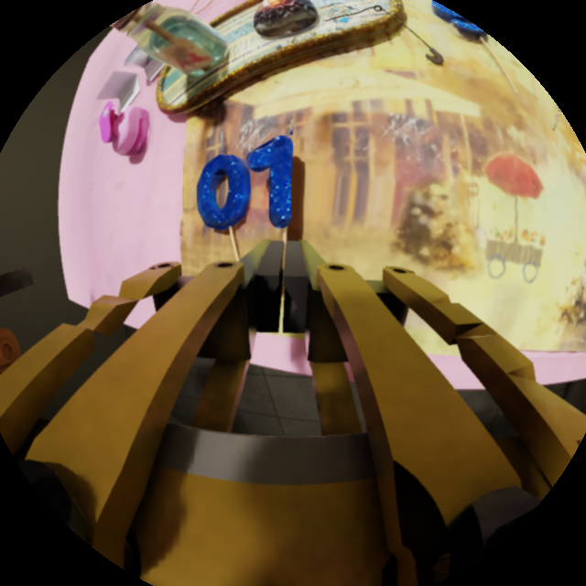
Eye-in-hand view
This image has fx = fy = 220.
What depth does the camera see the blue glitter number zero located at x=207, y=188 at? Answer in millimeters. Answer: Looks like 141 millimeters.
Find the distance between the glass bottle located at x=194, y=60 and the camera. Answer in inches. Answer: 3.8 inches or so.
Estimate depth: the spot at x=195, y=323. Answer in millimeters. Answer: The spot at x=195, y=323 sits about 28 millimeters away.
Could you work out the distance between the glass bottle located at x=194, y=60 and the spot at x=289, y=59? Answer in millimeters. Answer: That's roughly 79 millimeters.
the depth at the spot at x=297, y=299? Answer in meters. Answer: Its depth is about 0.070 meters.
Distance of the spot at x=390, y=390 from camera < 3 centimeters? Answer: yes
